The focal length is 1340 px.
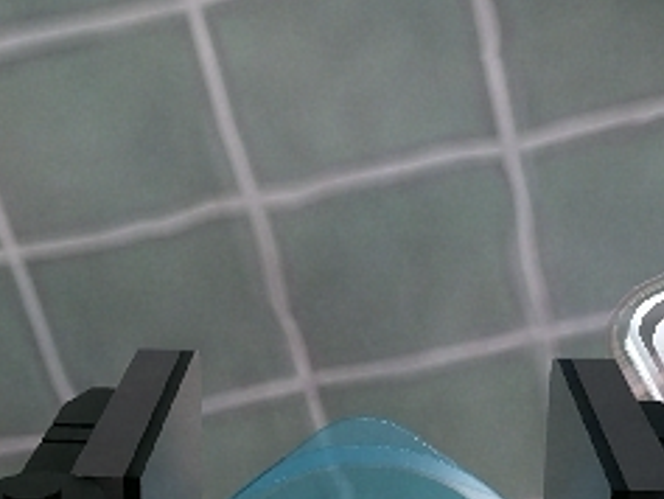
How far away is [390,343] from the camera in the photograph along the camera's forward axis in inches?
10.23

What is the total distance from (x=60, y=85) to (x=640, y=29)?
10.3 centimetres

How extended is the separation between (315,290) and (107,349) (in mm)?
43

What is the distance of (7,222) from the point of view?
252 mm

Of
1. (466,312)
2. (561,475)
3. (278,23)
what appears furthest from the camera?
(466,312)

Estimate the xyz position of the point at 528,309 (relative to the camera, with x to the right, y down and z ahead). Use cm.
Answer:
(3.7, 1.1, 25.7)

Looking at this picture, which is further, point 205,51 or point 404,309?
point 404,309

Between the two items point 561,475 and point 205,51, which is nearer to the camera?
point 561,475

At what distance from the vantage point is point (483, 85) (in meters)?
0.238

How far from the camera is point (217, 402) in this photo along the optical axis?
265 millimetres

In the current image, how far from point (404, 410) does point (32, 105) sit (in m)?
0.093

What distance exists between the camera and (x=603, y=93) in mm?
238

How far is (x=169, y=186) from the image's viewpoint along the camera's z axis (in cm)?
24.8

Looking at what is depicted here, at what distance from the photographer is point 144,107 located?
0.791ft

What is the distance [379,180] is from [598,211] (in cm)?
4.1

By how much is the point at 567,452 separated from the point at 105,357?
0.137 meters

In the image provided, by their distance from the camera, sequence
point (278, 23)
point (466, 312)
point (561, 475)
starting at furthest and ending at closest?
point (466, 312)
point (278, 23)
point (561, 475)

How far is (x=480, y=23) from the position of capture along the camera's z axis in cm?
23.4

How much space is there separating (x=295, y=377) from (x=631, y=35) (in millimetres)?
92

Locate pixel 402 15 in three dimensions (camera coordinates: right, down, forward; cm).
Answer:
(1.2, -4.1, 23.5)

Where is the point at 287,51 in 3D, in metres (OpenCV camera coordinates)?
(-0.008, -0.035, 0.237)

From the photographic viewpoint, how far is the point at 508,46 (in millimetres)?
235
